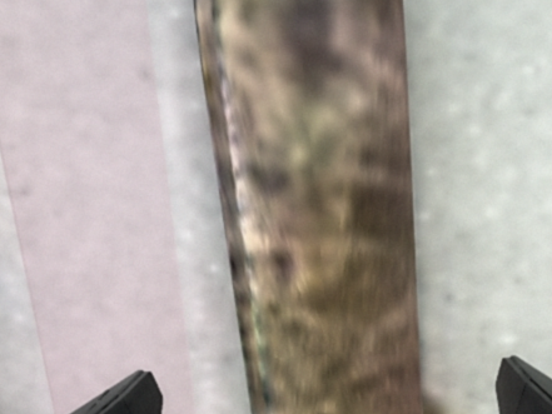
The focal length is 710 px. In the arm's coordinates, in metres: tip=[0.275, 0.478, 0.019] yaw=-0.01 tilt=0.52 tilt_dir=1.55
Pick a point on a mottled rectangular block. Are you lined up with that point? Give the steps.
Mottled rectangular block: pixel (329, 9)
Where the gripper would land: (326, 281)
Error right in the picture: about 0.004 m
Error up in the picture: about 0.067 m
Picture right, in the arm's axes = (cos(yaw), sin(yaw)) = (cos(-0.01), sin(-0.01)) = (1.000, -0.010)
Picture up, in the arm's axes = (-sin(yaw), cos(yaw)) = (0.010, 1.000)
Move = error right * picture right + error up * picture up = 0.004 * (1.000, -0.010) + 0.067 * (0.010, 1.000) = (0.005, 0.067) m
New position = tip + move = (0.275, 0.478) + (0.005, 0.067) = (0.280, 0.545) m
Length of the move = sqrt(0.005^2 + 0.067^2) = 0.067 m
Lined up (within 0.02 m)? 0.067 >= 0.02, so no
